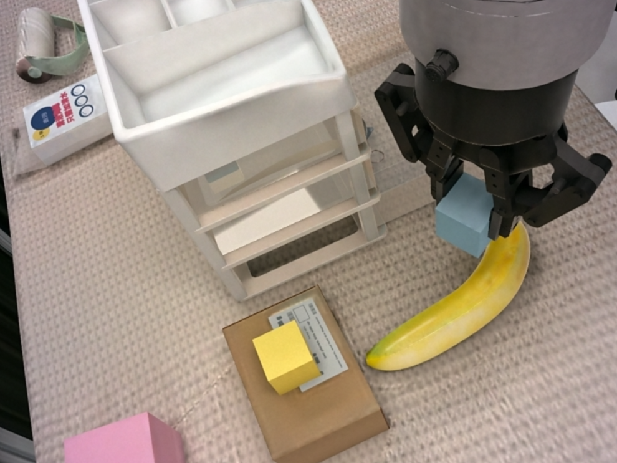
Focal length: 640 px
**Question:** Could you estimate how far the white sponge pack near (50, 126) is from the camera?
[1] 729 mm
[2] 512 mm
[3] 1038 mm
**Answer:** 1

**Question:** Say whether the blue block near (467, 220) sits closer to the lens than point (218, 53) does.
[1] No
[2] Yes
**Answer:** 2

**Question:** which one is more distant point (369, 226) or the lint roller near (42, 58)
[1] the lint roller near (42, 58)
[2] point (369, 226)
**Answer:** 1

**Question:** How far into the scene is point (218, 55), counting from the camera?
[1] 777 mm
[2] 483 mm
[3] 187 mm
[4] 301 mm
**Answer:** 2

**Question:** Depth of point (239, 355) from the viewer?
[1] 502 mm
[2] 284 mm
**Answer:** 1

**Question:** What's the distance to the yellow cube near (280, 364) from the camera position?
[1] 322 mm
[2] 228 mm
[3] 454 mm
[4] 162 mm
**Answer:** 3

